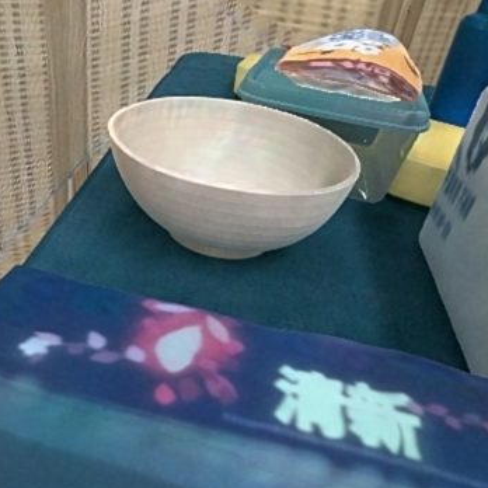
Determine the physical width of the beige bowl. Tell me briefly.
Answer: Maybe 9.9cm.
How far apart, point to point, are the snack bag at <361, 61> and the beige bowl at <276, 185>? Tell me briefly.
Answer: 8.6cm or so.
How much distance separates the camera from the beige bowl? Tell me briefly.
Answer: Maybe 28.4cm.
